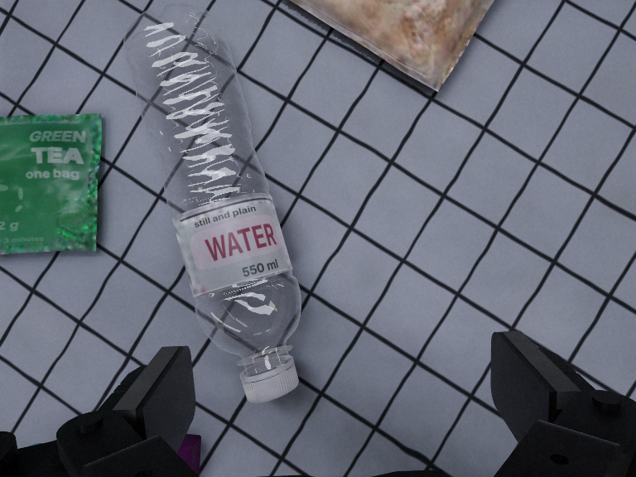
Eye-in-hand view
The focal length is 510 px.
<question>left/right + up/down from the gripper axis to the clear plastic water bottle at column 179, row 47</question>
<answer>Left by 8.3 centimetres, then up by 11.2 centimetres</answer>
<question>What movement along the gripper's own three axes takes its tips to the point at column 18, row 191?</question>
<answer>Left by 19.8 centimetres, then up by 3.2 centimetres, then forward by 17.7 centimetres</answer>
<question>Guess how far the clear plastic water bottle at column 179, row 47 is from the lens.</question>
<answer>About 27.1 centimetres</answer>
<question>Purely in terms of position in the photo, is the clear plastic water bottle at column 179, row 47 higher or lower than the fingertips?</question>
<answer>Higher</answer>
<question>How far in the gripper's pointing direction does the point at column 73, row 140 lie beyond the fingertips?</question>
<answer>About 18.8 centimetres</answer>
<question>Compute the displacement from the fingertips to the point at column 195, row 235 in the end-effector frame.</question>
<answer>Left by 7.3 centimetres, then up by 1.5 centimetres, then forward by 12.0 centimetres</answer>
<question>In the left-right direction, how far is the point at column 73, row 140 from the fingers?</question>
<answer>Left by 16.6 centimetres</answer>
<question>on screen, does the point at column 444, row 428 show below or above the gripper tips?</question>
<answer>Below</answer>
